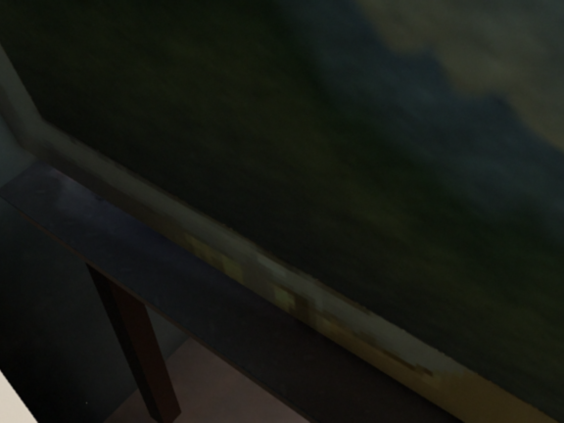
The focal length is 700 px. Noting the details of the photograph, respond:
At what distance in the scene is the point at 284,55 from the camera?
1.664 feet

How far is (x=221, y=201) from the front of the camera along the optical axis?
76.2 cm

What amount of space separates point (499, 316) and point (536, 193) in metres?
0.169

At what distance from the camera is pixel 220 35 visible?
539 mm

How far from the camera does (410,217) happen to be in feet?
1.830

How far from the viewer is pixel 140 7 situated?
1.906 feet

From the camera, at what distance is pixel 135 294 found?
93.2 cm

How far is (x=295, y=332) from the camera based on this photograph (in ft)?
2.814

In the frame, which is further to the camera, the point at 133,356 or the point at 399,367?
the point at 133,356

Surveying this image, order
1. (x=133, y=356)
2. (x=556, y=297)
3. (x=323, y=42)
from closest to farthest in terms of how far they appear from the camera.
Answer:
1. (x=323, y=42)
2. (x=556, y=297)
3. (x=133, y=356)

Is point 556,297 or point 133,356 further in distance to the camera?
point 133,356

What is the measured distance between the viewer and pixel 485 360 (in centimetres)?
65.4

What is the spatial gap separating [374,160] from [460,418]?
37.6cm

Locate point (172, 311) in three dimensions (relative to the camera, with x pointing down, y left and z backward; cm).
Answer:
(12.5, 13.6, -88.4)

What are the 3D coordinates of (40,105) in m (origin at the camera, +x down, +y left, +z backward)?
(-0.133, 0.302, -0.892)

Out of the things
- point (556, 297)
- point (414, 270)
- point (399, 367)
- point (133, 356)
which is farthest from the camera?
point (133, 356)

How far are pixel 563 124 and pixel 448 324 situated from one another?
29.7cm

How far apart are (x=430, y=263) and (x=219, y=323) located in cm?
35.8

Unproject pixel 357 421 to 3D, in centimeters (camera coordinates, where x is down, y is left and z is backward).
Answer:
(23.4, -8.4, -78.1)

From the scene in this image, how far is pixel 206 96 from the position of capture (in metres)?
0.620

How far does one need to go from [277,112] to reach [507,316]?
253mm

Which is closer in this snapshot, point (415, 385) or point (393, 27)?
point (393, 27)

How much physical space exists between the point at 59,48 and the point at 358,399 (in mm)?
501
